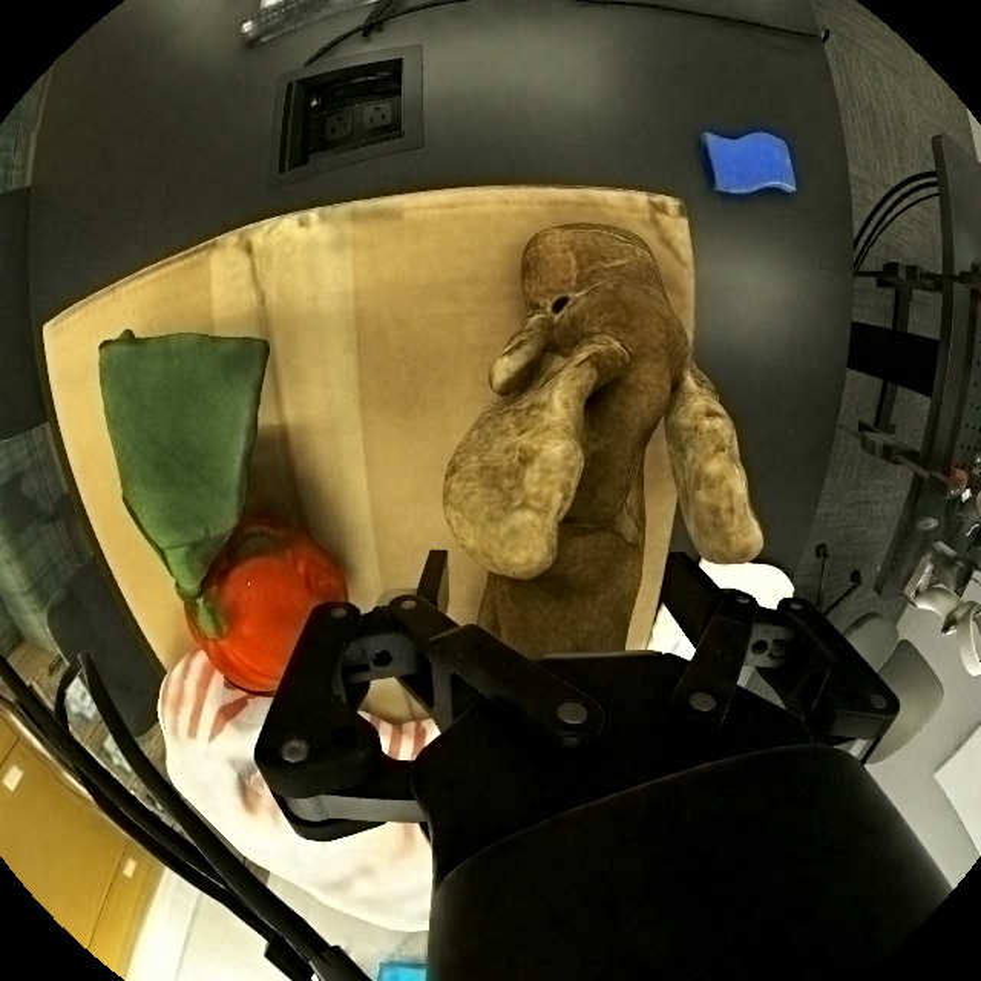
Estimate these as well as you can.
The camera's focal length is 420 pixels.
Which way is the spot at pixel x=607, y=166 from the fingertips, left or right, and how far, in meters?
Should be 0.091 m right.
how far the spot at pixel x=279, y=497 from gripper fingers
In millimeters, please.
Close to 129 mm.
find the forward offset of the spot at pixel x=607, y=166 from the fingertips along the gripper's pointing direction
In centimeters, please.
About 24.7 cm.
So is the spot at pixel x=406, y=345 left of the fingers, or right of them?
Hmm, left.
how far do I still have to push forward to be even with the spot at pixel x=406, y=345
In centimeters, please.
Looks like 1.0 cm.
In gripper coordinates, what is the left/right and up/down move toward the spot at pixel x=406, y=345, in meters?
It's 0.059 m left and 0.086 m up.
